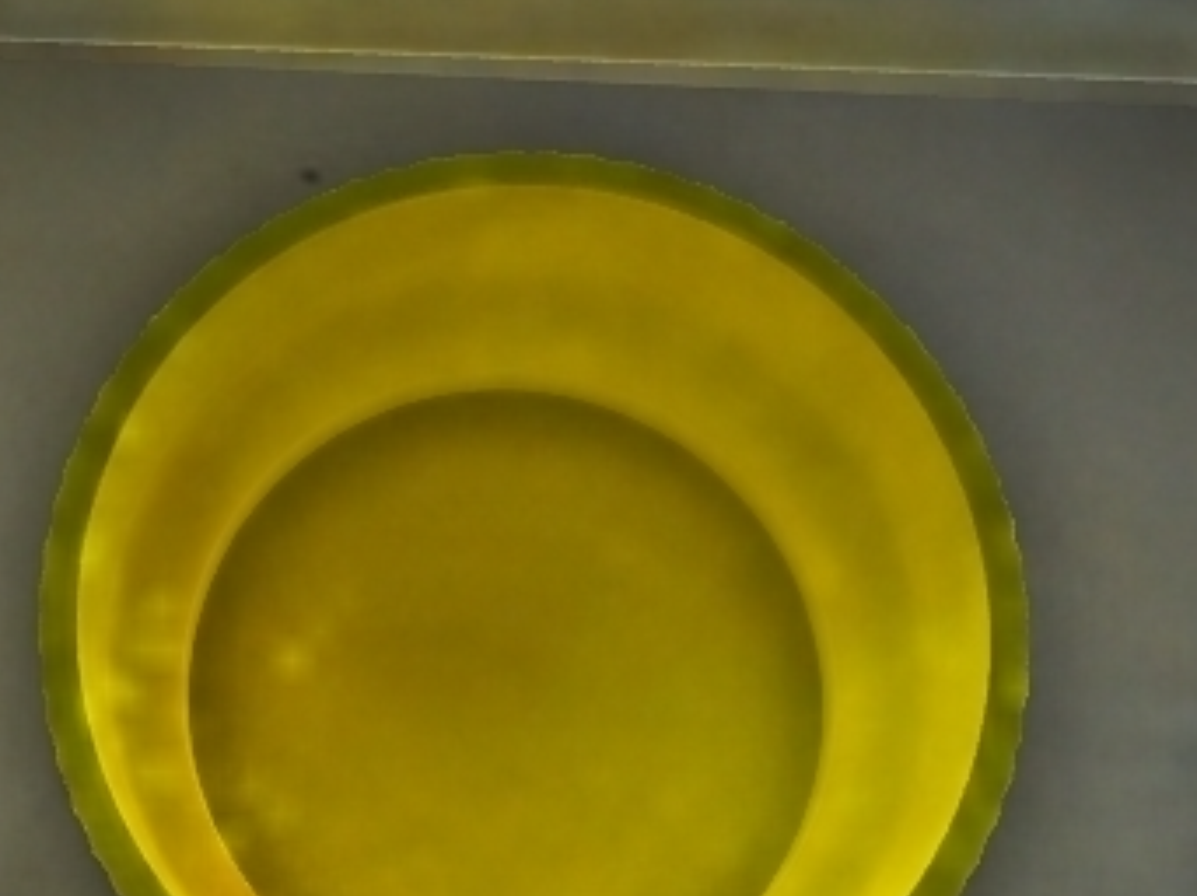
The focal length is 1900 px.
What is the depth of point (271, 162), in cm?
15.9
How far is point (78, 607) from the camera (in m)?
0.112
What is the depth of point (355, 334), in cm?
13.5
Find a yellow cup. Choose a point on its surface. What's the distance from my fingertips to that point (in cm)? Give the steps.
Where the fingertips would meet: pixel (523, 734), depth: about 10.9 cm
Yellow cup: pixel (519, 708), depth: about 14.1 cm
Ahead = object depth - fingertip depth = 14.1 - 10.9 = 3.2 cm
Right of the fingertips: about 0.2 cm
Down from the fingertips: about 0.3 cm
Straight-line distance = sqrt(ahead^2 + right^2 + down^2) = sqrt(3.2^2 + 0.2^2 + 0.3^2) = 3.2 cm
